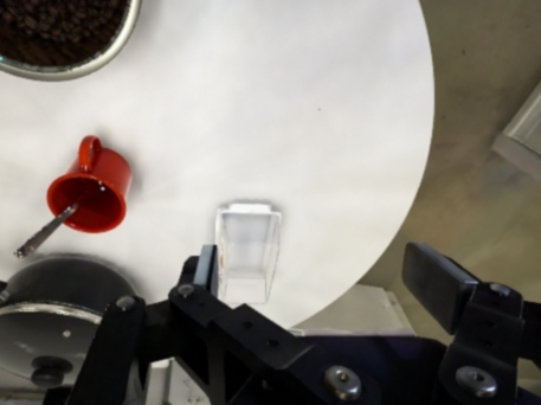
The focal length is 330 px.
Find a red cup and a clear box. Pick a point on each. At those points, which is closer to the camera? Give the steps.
Red cup: pixel (87, 165), depth ≈ 39.1 cm
Clear box: pixel (245, 270), depth ≈ 49.2 cm
Compare the depths: 39.1 < 49.2
Answer: red cup
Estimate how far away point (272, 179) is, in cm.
49.5
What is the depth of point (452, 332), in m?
0.119
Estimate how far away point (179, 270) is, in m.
0.600
